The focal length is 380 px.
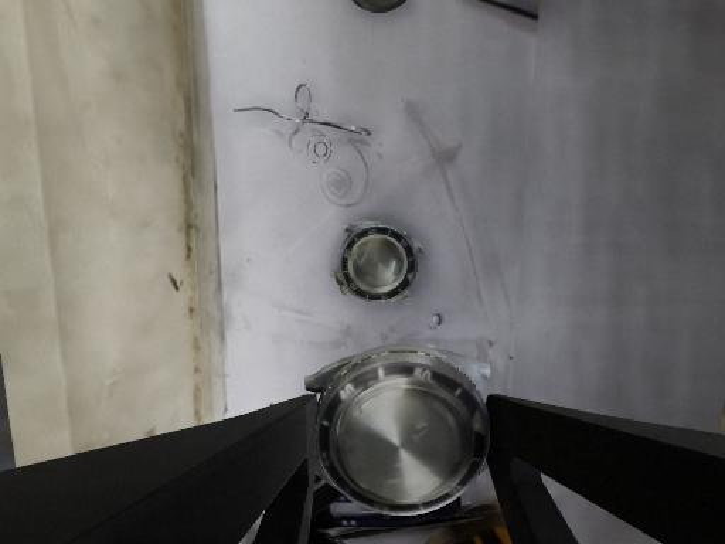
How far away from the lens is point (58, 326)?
10.9 centimetres

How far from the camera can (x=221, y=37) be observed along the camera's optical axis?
0.18 meters

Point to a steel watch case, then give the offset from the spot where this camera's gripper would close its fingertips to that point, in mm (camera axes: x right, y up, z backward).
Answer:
(412,403), offset (2, 7, 7)

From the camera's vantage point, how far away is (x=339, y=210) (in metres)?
0.19

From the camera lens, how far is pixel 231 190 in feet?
0.62

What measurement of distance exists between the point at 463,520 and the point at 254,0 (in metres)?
0.28

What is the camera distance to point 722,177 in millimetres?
190

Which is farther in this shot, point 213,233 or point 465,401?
point 213,233

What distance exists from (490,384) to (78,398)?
0.595 feet

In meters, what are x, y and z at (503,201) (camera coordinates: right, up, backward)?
(0.071, 0.035, -0.191)

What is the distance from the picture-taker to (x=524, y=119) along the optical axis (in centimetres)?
18.5

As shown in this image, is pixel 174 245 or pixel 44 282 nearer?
pixel 44 282

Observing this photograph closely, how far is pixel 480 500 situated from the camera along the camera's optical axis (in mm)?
215

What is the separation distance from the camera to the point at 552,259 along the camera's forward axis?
0.20 meters

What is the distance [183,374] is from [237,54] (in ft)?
0.51

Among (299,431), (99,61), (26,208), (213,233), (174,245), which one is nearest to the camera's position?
(299,431)

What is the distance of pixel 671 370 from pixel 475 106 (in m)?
0.18

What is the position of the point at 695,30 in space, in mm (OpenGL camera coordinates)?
(158, 115, -180)
